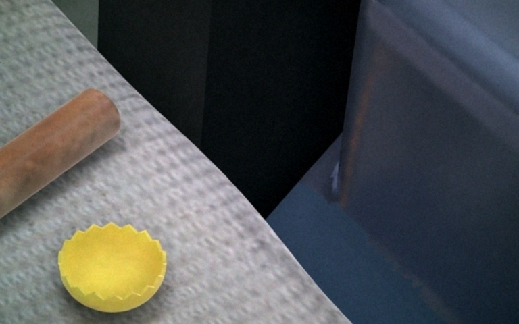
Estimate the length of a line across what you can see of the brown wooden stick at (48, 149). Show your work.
True size ≈ 2.6 cm
Edges: (32, 126), (64, 171)
Size in pixels = √((64 - 32)² + (171 - 126)²) = 55 px
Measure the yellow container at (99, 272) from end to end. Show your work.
True size ≈ 4.7 cm
Edges: (58, 266), (166, 266)
Size in pixels = 166 - 58 = 108 px
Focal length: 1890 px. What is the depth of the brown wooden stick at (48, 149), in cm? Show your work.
Distance = focal length × true size / size in pixels = 1890 × 2.6 / 55 = 89.3 cm
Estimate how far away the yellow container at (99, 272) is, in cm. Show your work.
Distance = focal length × true size / size in pixels = 1890 × 4.7 / 108 = 82.2 cm
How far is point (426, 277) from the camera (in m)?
1.037
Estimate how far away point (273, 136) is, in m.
1.153
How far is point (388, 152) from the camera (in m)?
1.028
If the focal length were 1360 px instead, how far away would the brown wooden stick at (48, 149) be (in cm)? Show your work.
Distance = focal length × true size / size in pixels = 1360 × 2.6 / 55 = 64.3 cm
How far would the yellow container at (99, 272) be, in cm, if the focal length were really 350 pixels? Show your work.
Distance = focal length × true size / size in pixels = 350 × 4.7 / 108 = 15.2 cm
